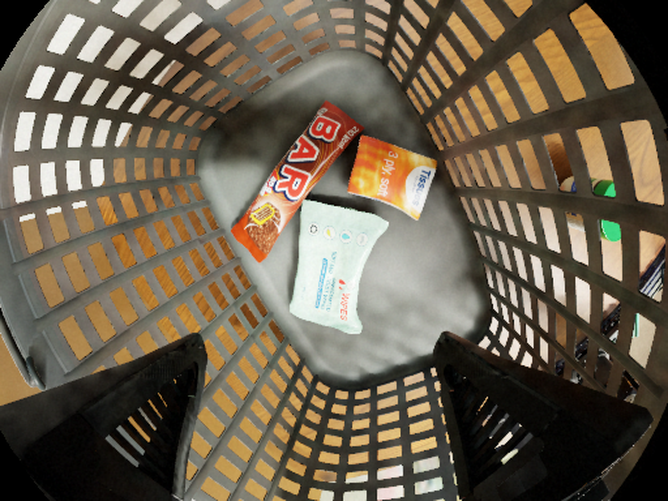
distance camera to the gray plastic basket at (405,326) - 28.5 centimeters
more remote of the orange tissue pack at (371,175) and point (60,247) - The orange tissue pack at (371,175)
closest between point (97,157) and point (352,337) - Point (97,157)
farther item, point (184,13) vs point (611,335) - Point (611,335)
